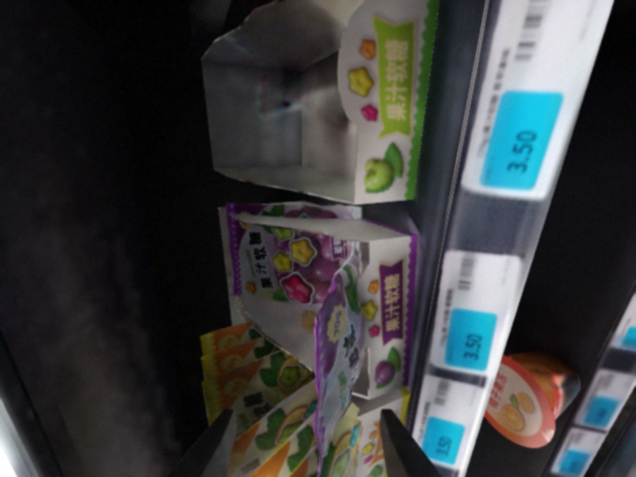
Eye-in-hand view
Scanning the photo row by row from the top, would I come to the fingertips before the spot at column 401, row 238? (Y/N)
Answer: N
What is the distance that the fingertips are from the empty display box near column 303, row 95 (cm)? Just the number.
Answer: 29.4
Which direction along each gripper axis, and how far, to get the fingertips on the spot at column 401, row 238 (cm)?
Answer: right by 5.3 / up by 5.4 / forward by 6.9
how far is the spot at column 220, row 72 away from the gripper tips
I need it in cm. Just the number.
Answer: 29.6
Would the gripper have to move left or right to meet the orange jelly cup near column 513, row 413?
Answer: right
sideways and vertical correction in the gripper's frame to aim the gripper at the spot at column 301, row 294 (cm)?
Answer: left by 1.0 / down by 1.9
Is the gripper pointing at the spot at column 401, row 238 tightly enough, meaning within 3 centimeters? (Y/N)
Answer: N
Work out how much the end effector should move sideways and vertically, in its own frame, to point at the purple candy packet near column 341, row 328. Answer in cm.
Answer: right by 1.5 / up by 2.2
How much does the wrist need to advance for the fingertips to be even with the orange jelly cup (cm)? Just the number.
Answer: 13.2
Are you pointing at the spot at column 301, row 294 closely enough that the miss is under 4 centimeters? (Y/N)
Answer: Y
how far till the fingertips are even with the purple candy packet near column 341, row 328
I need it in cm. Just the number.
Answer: 2.9
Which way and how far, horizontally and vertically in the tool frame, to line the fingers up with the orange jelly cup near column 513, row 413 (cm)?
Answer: right by 20.3 / down by 15.3
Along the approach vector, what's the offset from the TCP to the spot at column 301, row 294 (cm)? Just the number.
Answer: 13.5
